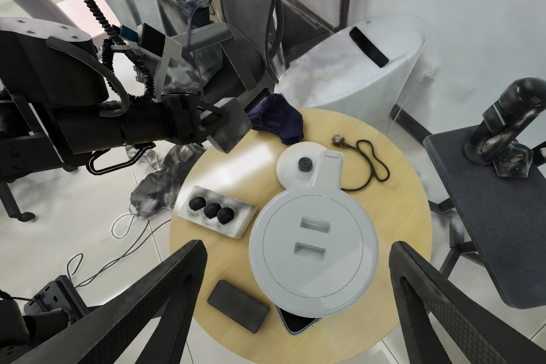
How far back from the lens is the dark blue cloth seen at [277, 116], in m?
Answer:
~0.540 m.
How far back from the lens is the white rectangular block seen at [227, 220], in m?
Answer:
~0.431 m.
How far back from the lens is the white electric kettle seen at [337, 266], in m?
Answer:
~0.190 m.
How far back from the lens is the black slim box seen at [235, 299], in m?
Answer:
~0.391 m.
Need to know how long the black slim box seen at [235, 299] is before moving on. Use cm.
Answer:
~11.8 cm.
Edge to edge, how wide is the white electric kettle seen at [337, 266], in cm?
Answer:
~12.9 cm.
